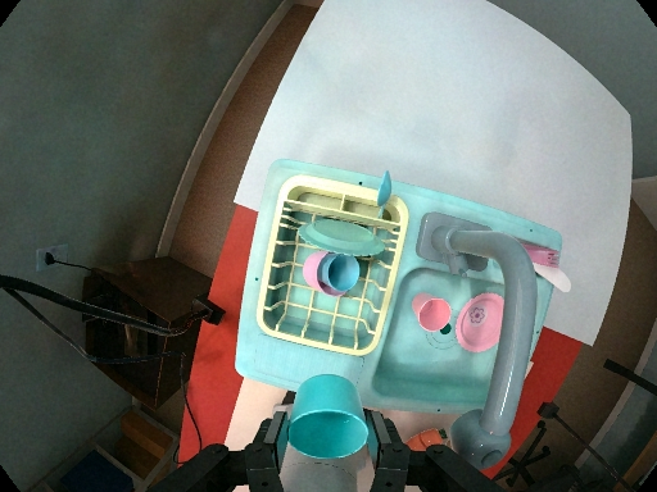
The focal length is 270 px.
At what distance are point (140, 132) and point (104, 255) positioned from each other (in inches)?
18.22

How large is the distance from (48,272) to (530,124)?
126.1 centimetres

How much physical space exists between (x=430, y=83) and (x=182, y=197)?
3.758 ft

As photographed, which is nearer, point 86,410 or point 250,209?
point 250,209

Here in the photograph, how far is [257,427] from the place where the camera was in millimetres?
426

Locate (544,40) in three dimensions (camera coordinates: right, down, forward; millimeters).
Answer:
(480, -457, 339)

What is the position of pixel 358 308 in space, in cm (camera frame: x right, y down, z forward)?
(3.7, 7.7, 32.8)

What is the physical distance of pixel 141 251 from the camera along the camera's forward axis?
0.990 meters

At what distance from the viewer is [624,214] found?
35.1 cm

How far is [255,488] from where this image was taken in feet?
0.215

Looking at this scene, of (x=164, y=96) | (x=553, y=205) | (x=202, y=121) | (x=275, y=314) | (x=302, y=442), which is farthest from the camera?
(x=202, y=121)

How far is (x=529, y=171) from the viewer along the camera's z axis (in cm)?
36.7

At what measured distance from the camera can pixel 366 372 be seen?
0.293m

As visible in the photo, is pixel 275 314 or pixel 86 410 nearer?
pixel 275 314

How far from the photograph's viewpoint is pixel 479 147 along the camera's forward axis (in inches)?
14.64

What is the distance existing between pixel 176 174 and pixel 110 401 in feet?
4.149

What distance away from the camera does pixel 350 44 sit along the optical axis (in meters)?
0.373

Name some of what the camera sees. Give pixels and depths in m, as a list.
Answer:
- dark box (143,310): 0.698 m
- pink cup (433,319): 0.320 m
- toy sink (439,245): 0.241 m
- yellow dish rack (357,209): 0.313 m
- teal plate (326,233): 0.259 m
- teal cup (325,406): 0.131 m
